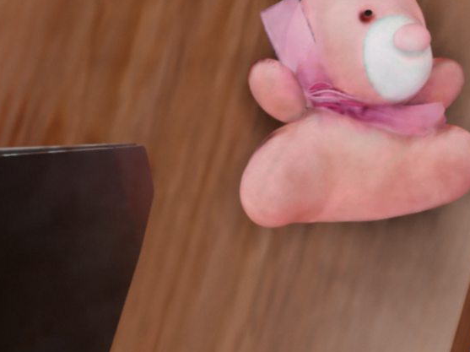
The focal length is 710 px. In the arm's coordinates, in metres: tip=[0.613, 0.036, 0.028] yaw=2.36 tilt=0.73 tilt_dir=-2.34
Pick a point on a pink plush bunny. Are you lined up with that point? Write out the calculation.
Pink plush bunny: pixel (372, 73)
Where the gripper would land if it went straight down: (353, 157)
Gap right in the image: about 0.004 m
Gap up in the image: about 0.018 m
Image right, in the arm's axes = (cos(yaw), sin(yaw)) = (cos(2.36), sin(2.36)) = (-0.710, 0.704)
Image up, in the arm's axes = (-sin(yaw), cos(yaw)) = (-0.704, -0.710)
Move = gap right * image right + gap up * image up = 0.004 * (-0.710, 0.704) + 0.018 * (-0.704, -0.710) = (-0.016, -0.010) m
New position = tip + move = (0.613, 0.036) + (-0.016, -0.010) = (0.597, 0.026) m
Distance to move = sqrt((-0.016)^2 + (-0.010)^2) = 0.019 m
Lined up (within 0.02 m)? 0.019 < 0.02, so yes
